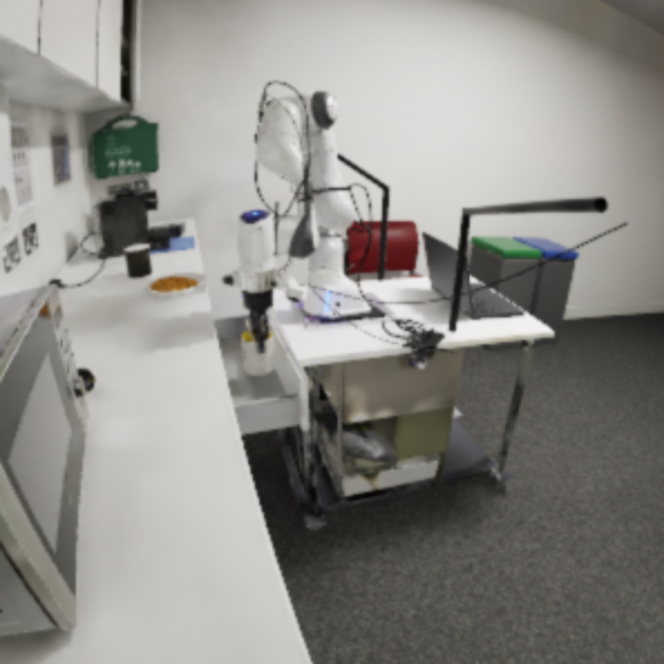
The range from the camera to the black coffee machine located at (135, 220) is 1.8m.
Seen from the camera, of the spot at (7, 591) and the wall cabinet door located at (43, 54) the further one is the wall cabinet door located at (43, 54).
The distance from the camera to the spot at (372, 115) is 2.6m.
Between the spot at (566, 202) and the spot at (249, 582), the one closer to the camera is the spot at (249, 582).
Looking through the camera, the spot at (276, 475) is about 1.9m away.
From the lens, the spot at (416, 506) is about 1.7m away.
